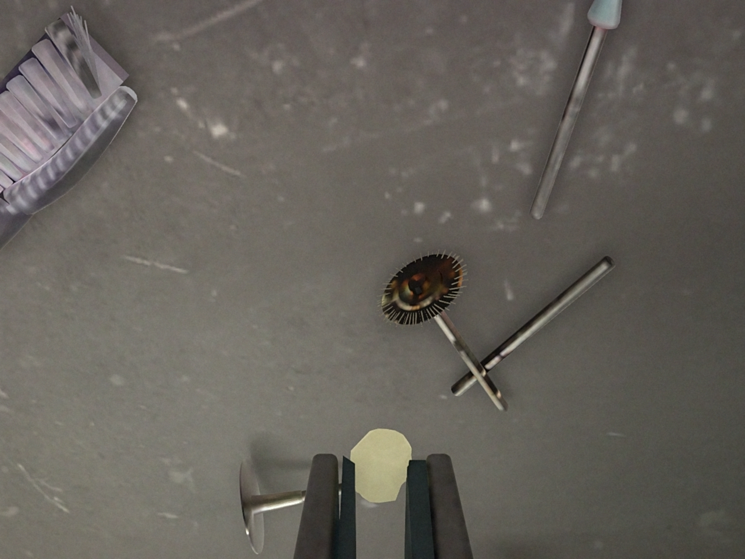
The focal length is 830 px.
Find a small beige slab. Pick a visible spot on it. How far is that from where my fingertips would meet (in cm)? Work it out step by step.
Where the fingertips would meet: at (381, 508), depth ~ 13.6 cm
Small beige slab: at (375, 484), depth ~ 13.0 cm
Ahead = object depth - fingertip depth = 13.0 - 13.6 = -0.6 cm
Right of the fingertips ~ -0.1 cm
Down from the fingertips ~ -0.5 cm
Straight-line distance = sqrt(ahead**2 + right**2 + down**2) = sqrt((-0.6)**2 + (-0.1)**2 + (-0.5)**2) = 0.8 cm
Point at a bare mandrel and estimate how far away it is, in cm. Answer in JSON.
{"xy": [593, 277], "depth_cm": 15.6}
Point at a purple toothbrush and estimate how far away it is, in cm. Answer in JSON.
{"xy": [77, 91], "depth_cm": 13.7}
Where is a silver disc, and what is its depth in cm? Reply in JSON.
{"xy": [253, 521], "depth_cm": 19.0}
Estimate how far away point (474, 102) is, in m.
0.143
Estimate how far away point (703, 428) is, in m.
0.180
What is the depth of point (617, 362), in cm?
17.2
